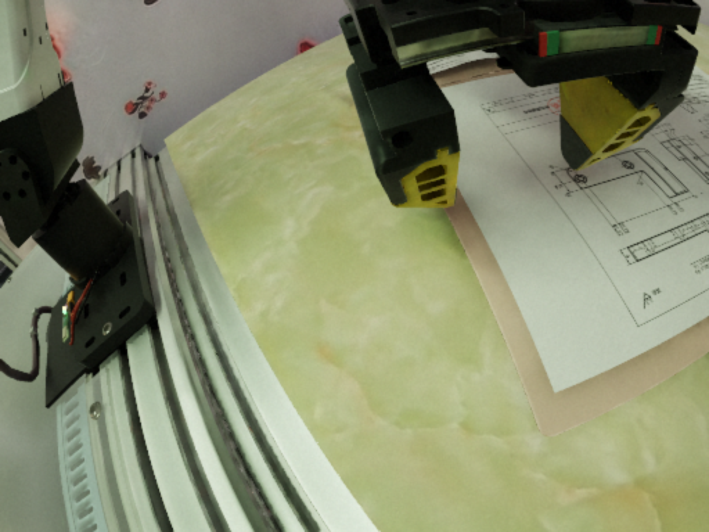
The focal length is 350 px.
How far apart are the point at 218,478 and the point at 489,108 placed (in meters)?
0.26

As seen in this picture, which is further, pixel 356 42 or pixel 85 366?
pixel 85 366

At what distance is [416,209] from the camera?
181 millimetres

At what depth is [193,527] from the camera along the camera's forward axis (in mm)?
111

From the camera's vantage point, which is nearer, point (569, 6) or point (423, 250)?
point (569, 6)

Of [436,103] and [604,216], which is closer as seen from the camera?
[436,103]

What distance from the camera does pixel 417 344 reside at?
5.33 inches

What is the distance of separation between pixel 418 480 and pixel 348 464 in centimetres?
2.6

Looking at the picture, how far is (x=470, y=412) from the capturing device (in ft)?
0.37

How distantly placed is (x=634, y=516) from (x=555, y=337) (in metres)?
0.07

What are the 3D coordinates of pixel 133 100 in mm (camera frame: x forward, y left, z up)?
(429, 339, 254)

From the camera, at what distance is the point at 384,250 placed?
0.17 m

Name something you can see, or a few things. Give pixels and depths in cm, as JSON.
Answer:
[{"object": "pinkish-brown folder", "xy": [573, 403], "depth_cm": 9.9}]

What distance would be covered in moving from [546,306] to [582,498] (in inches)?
2.86

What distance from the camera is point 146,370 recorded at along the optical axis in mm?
174

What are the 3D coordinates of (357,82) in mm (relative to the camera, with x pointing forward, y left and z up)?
(117, -1, 66)

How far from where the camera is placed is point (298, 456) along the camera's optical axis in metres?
0.14

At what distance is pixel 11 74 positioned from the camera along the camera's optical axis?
0.11m
